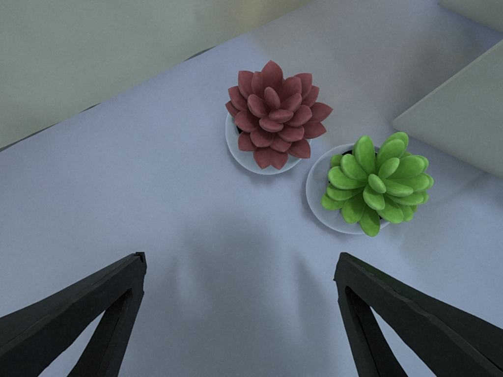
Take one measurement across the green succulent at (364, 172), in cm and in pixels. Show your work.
True size ≈ 5.6 cm
Opposite edges: (351, 143), (387, 224)
Size in pixels = √((387 − 351)² + (224 − 143)²) = 89 px
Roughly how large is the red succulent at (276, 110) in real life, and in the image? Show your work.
True size ≈ 6.3 cm
Opposite edges: (256, 172), (288, 77)
Size in pixels = √((288 − 256)² + (172 − 77)²) = 100 px
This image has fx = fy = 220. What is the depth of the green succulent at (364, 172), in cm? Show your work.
Depth = focal length × true size / size in pixels = 220 × 5.6 / 89 = 13.8 cm
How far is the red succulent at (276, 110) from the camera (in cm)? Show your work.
Depth = focal length × true size / size in pixels = 220 × 6.3 / 100 = 13.9 cm
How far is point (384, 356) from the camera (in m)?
0.073
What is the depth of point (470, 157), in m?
0.182
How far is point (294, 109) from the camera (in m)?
0.119
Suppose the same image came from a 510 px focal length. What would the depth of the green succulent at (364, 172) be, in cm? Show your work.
Depth = focal length × true size / size in pixels = 510 × 5.6 / 89 = 32.1 cm
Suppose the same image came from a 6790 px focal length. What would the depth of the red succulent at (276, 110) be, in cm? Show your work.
Depth = focal length × true size / size in pixels = 6790 × 6.3 / 100 = 427.8 cm
